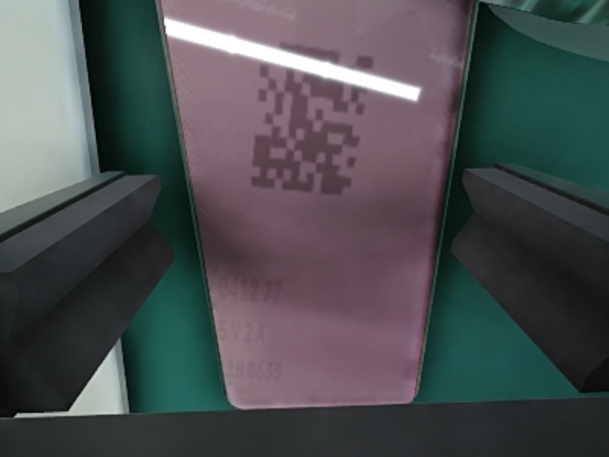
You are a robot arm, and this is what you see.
Query: 20cm: is pixel (208, 392) farther than that from the camera?
Result: no
Query: Does pixel (52, 246) fall at a range of less than 2.6cm from the camera?
Result: no
Query: depth of pixel (301, 359)
Result: 12cm
Query: How far off is pixel (517, 67) from whoever took this picture?
Result: 11cm
Query: Checking: how far is pixel (289, 295) from my camera right now?
Result: 12cm
Query: Answer this for the image: pixel (84, 258) closer to the camera than pixel (199, 404)?
Result: yes
Query: Using depth, how far is pixel (84, 258) from pixel (52, 246)?
Result: 1cm
